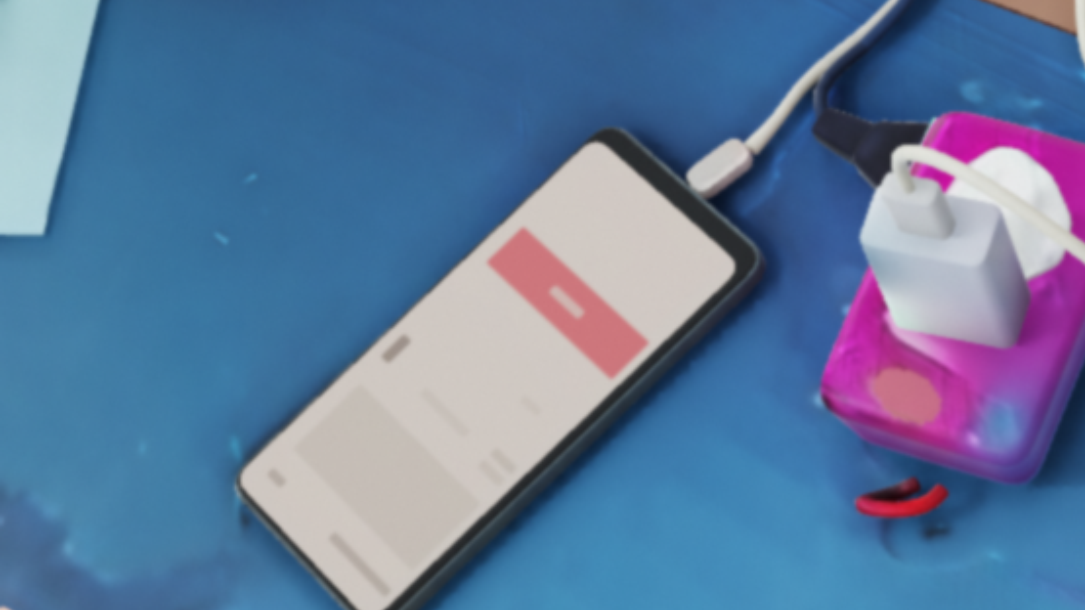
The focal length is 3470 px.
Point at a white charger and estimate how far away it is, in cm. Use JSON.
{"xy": [925, 272], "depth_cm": 92.6}
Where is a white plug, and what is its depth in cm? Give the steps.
Position in the image: (910, 217)
Edges: (883, 200), (951, 212)
Size in the image = √((951 - 883)² + (212 - 200)²) = 69 px
True size ≈ 1.9 cm
Depth = focal length × true size / size in the image = 3470 × 1.9 / 69 = 95.6 cm
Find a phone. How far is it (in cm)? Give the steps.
Position in the image: (519, 358)
Edges: (302, 564), (695, 192)
Size in the image = √((695 - 302)² + (564 - 192)²) = 541 px
True size ≈ 16.1 cm
Depth = focal length × true size / size in the image = 3470 × 16.1 / 541 = 103.3 cm
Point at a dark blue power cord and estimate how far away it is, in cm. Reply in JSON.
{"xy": [888, 24], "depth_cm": 104.9}
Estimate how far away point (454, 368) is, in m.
1.036
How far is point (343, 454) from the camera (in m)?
1.033
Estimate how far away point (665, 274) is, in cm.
102.9
